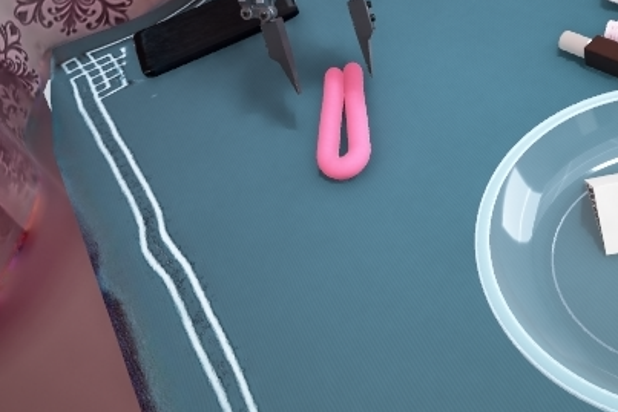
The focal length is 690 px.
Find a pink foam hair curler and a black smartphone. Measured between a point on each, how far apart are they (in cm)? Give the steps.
Pink foam hair curler: pixel (330, 123), depth ≈ 54.5 cm
Black smartphone: pixel (172, 34), depth ≈ 69.4 cm
Offset in the image plane ≈ 20.2 cm
Depth offset = 69.4 - 54.5 = 14.9 cm
Distance = √(offset in the image plane² + depth offset²) = √(20.2² + 14.9²) = 25.1 cm
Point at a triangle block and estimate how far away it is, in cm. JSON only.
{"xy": [612, 207], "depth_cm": 42.5}
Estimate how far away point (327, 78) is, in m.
0.582
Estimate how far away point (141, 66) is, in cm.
67.0
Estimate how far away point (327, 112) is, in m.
0.553
